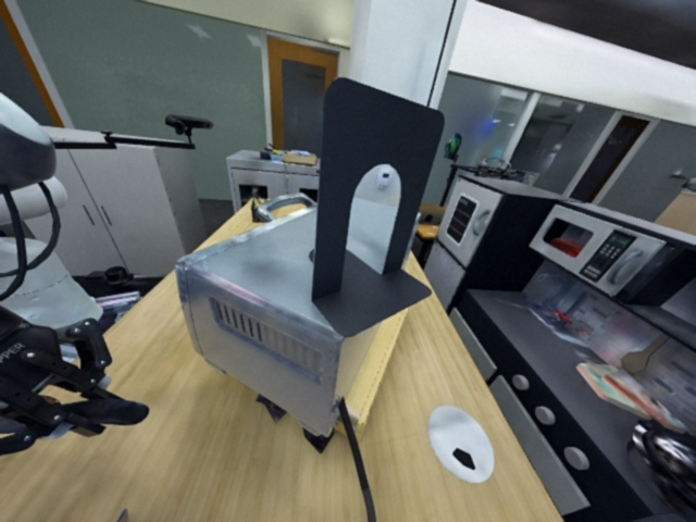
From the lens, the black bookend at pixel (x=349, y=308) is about 19.0cm away.
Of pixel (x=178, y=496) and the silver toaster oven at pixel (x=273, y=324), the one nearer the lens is the silver toaster oven at pixel (x=273, y=324).
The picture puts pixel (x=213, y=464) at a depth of 27.9cm.
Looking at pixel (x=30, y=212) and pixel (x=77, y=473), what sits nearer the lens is pixel (x=77, y=473).
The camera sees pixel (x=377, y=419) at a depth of 34.2cm.
